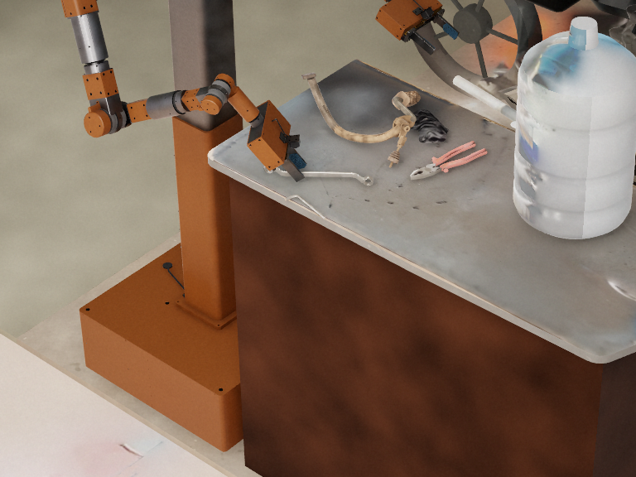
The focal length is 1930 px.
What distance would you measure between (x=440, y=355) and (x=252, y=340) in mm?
673

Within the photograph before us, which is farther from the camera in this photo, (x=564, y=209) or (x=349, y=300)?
(x=349, y=300)

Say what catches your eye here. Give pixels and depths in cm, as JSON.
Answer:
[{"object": "black rag", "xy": [431, 127], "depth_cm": 470.7}, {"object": "silver offset ring spanner", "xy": [348, 174], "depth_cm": 457.2}, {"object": "pink handled pliers", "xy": [427, 169], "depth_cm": 458.7}, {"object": "translucent water jug", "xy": [570, 201], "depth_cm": 428.7}]

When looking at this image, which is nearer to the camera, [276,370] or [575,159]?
[575,159]

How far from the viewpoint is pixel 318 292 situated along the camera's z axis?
468.4 centimetres

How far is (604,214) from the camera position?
14.192 feet

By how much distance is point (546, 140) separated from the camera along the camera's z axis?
421.6 cm

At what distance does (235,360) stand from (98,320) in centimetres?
42.9

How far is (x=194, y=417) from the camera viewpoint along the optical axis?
5.270 metres

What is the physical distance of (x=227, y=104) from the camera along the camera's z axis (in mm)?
5002

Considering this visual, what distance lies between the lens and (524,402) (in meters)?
4.350

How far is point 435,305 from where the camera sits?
440.1 centimetres

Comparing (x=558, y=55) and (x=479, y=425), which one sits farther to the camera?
(x=479, y=425)

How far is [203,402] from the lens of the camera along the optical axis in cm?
519.9

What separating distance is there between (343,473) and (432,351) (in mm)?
635

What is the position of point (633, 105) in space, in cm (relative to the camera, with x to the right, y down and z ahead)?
(68.6, -28.9, 419.3)

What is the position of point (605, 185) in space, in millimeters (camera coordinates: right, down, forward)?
(636, -118, 4270)

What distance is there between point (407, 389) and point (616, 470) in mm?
544
